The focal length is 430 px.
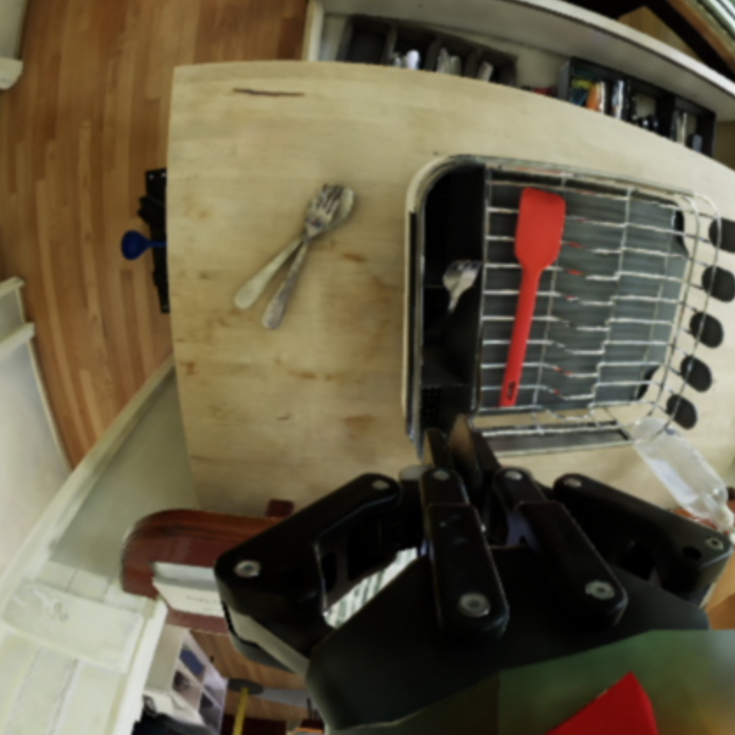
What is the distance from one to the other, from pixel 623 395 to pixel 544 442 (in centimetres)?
17.9

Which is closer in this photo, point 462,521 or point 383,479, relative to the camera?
point 462,521

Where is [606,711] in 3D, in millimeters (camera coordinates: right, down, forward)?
(21, 31, 25)

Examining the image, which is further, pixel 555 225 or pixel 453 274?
pixel 555 225

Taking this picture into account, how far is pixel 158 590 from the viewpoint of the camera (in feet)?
1.694

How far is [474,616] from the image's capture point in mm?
62

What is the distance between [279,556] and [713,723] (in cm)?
8.1

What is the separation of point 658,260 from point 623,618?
21.81 inches

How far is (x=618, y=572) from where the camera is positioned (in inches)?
3.00

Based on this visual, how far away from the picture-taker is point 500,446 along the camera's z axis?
1.597 ft

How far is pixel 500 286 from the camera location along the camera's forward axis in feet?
1.532

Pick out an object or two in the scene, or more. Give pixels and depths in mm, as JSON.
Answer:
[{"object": "silver fork", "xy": [320, 221], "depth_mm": 456}, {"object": "clear bottle", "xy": [690, 479], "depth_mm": 456}, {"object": "red spatula", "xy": [539, 249], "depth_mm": 420}, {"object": "dish rack", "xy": [711, 337], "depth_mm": 397}]

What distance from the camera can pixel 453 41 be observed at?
0.483 metres

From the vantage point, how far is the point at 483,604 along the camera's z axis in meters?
0.064

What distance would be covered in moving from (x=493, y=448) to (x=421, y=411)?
98 millimetres

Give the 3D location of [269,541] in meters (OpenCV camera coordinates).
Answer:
(-0.022, 0.039, 0.088)

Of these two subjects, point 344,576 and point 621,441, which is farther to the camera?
point 621,441

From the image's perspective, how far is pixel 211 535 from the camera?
471 millimetres
